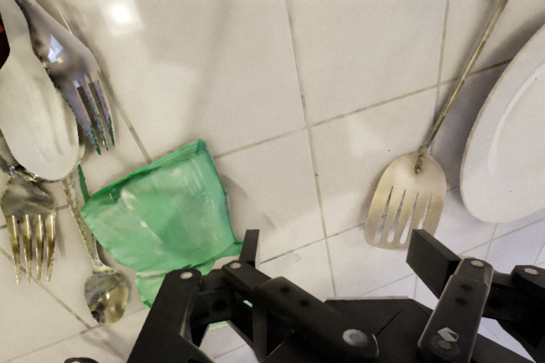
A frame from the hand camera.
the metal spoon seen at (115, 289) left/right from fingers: 6.4 inches left
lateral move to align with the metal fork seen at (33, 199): 7.2 inches left
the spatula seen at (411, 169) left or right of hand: Right
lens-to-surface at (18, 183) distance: 6.5 inches
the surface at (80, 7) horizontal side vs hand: Left
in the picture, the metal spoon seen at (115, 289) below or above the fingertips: Below
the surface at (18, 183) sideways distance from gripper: 7.2 inches left
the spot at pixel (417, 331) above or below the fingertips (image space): Below
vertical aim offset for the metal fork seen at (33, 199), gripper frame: 0.8 inches up
